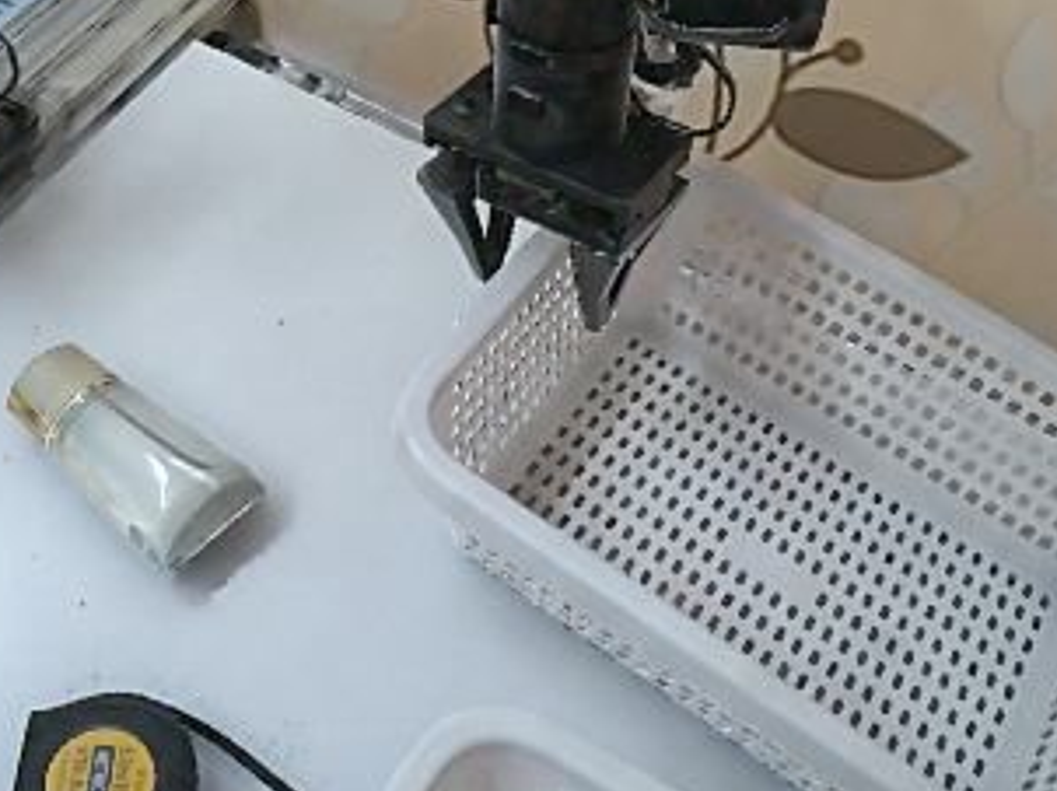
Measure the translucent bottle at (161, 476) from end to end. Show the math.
True size: about 9.0 cm
Opposite edges: (77, 392), (216, 531)
Apparent size = sqrt((216 - 77)^2 + (531 - 392)^2) = 197 px
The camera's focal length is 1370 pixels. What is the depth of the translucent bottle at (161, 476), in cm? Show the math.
Depth = focal length * true size / apparent size = 1370 * 9.0 / 197 = 62.6 cm
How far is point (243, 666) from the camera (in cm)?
60.0
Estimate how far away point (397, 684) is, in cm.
60.9
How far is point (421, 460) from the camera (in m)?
0.561
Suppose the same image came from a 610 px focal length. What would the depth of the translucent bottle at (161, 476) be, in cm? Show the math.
Depth = focal length * true size / apparent size = 610 * 9.0 / 197 = 27.9 cm
